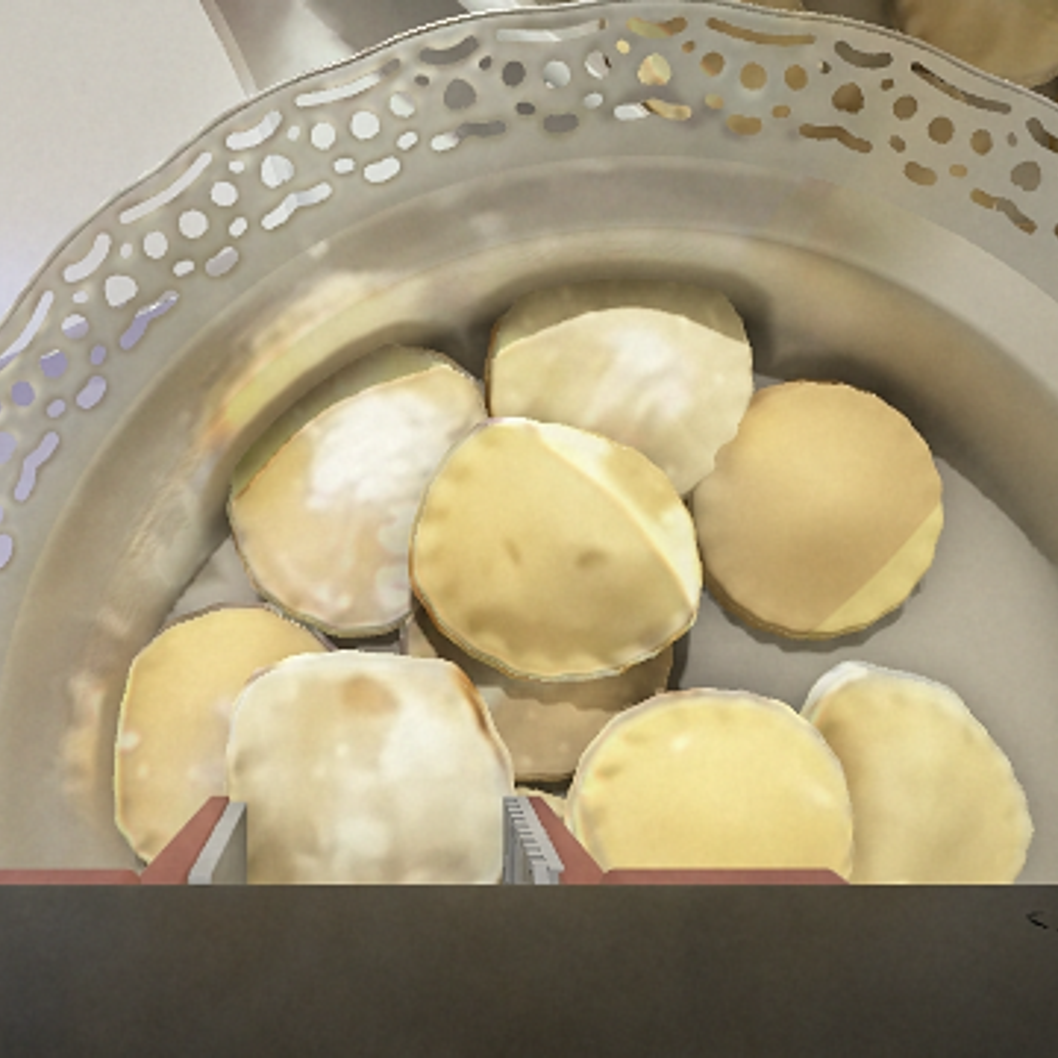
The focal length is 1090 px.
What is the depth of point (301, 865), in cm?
18.3
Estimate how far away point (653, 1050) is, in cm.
7.1
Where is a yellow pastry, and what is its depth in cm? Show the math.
Location: (524, 580)
Edges: (414, 523), (698, 588)
Apparent size = sqrt((698 - 414)^2 + (588 - 523)^2) = 291 px
True size: about 5.4 cm
Distance from the camera = focal length * true size / apparent size = 1090 * 5.4 / 291 = 20.2 cm
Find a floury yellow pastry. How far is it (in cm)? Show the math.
Location: (312, 556)
Edges: (299, 619), (395, 344)
Apparent size = sqrt((395 - 299)^2 + (619 - 344)^2) = 291 px
True size: about 5.6 cm
Distance from the camera = focal length * true size / apparent size = 1090 * 5.6 / 291 = 21.0 cm
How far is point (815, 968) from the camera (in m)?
0.084
